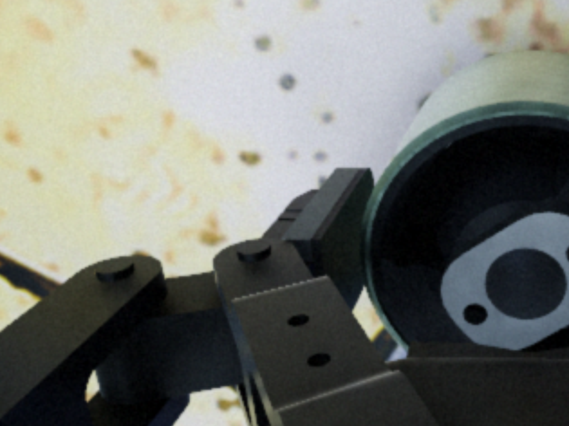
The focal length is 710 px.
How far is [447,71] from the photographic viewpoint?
166mm

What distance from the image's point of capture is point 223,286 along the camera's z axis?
11.1 cm

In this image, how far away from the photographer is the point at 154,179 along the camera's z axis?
0.20 metres

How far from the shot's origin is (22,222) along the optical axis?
22.3 cm

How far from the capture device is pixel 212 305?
0.381 ft

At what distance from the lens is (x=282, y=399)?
0.248 ft

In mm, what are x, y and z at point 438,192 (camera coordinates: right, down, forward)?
(31, -4, 140)

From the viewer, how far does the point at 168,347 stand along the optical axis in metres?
0.12

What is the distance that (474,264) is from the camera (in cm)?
12.0

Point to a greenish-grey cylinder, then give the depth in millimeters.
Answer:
(566, 186), 116 millimeters
